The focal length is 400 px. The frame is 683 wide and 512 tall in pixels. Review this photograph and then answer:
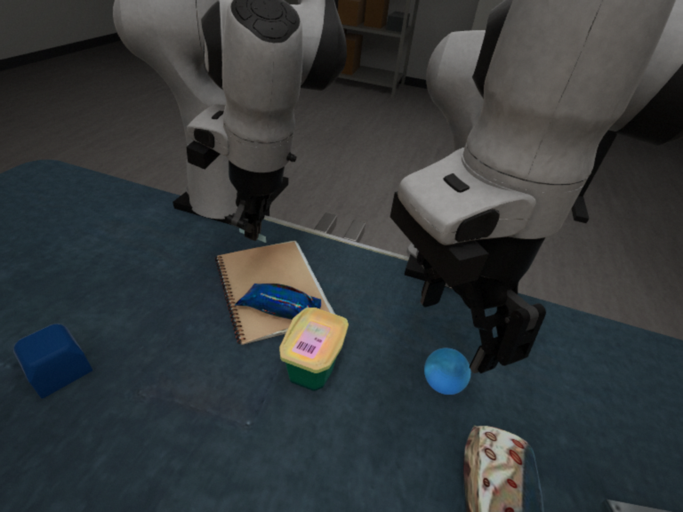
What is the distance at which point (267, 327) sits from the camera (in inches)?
23.99

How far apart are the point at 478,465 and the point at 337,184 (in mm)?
2116

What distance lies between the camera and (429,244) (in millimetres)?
295

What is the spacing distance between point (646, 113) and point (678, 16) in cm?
6.1

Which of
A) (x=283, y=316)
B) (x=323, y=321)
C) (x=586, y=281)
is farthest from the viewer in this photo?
(x=586, y=281)

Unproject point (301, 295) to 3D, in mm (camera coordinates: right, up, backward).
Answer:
(-64, -63, -630)

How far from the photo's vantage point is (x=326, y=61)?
0.504 metres

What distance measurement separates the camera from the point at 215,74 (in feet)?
1.523

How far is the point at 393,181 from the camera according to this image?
2525mm

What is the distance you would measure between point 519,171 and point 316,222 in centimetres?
187.7

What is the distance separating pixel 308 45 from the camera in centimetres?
48.8

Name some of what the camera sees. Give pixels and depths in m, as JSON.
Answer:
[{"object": "blue snack packet", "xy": [280, 304], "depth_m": 0.614}, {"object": "blue ball", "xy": [452, 371], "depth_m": 0.520}, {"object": "blue toy block", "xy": [56, 367], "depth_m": 0.495}]

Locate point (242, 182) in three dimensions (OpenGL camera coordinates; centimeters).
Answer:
(-13.2, 9.8, -53.0)

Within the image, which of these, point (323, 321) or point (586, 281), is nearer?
point (323, 321)

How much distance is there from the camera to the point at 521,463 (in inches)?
17.03

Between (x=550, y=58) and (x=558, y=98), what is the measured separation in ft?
0.073

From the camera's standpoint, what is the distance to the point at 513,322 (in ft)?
1.056

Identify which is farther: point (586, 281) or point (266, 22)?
point (586, 281)
